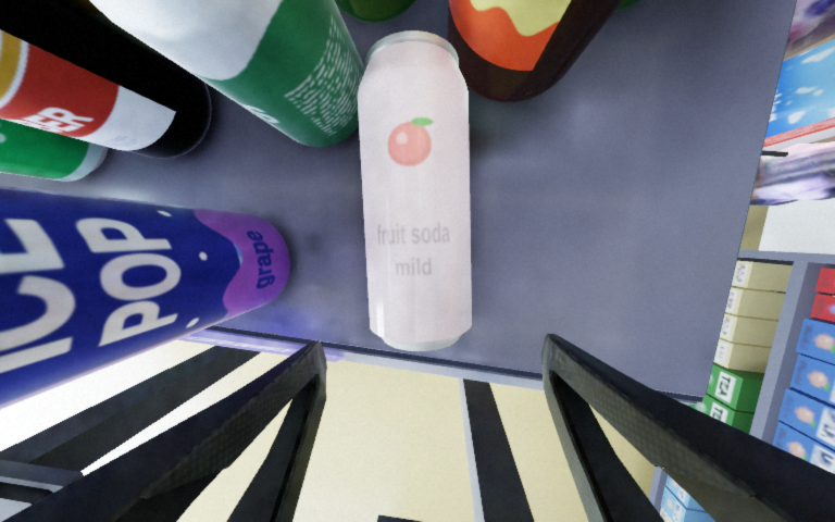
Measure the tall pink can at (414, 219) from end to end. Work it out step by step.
Physical span ~ 14.3 cm
Endpoints: (411, 30), (417, 351)
Span in the image = sqrt((417 - 411)**2 + (351 - 30)**2) = 321 px
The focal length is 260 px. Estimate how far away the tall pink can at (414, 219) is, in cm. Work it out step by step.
Depth = focal length * physical span / span in the image = 260 * 14.3 / 321 = 11.6 cm
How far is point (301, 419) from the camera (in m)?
0.09
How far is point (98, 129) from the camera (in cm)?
13.1
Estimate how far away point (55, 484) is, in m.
0.20
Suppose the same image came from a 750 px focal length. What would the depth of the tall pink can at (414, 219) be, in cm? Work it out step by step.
Depth = focal length * physical span / span in the image = 750 * 14.3 / 321 = 33.4 cm
